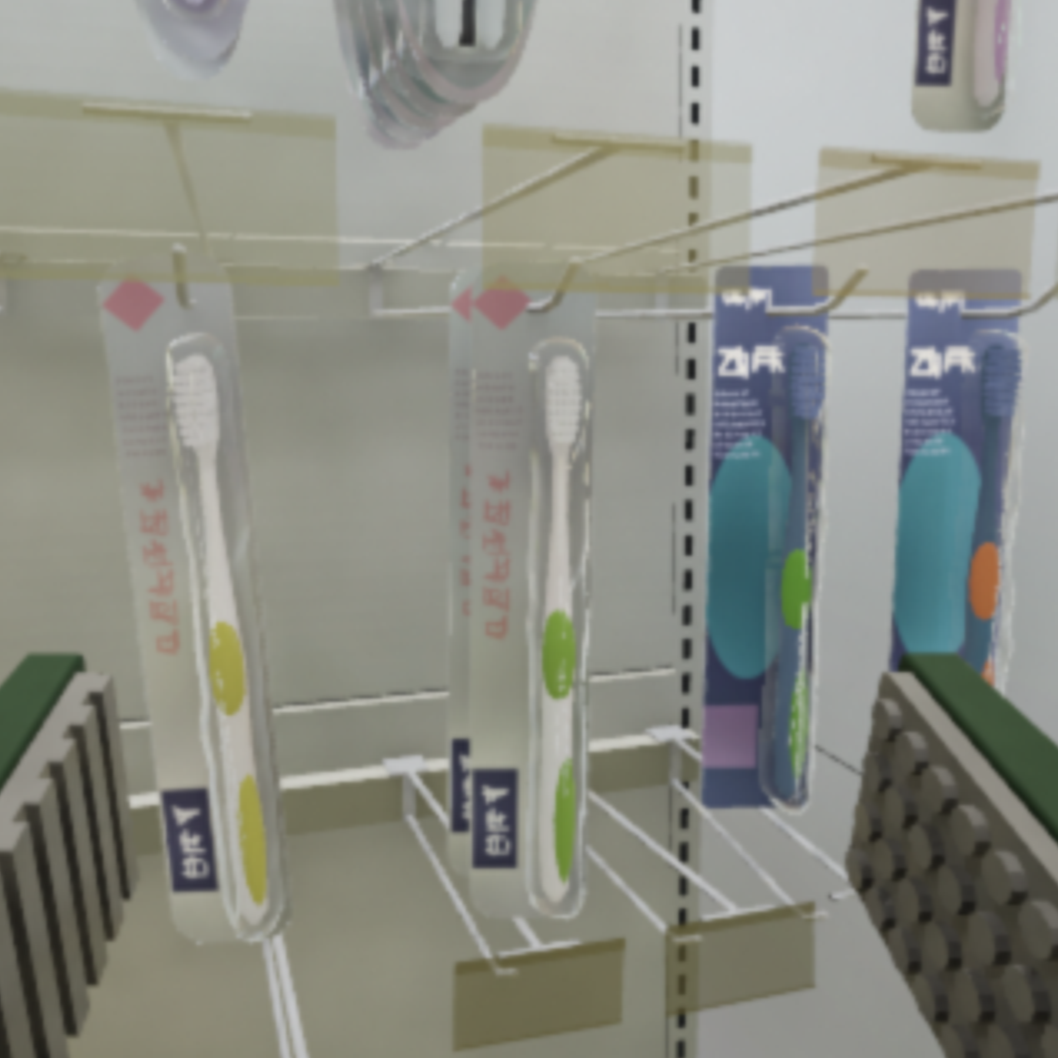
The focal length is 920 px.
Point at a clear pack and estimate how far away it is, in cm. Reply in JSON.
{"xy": [197, 580], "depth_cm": 28.7}
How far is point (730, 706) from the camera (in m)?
0.374
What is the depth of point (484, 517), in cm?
31.9
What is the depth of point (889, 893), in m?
0.076
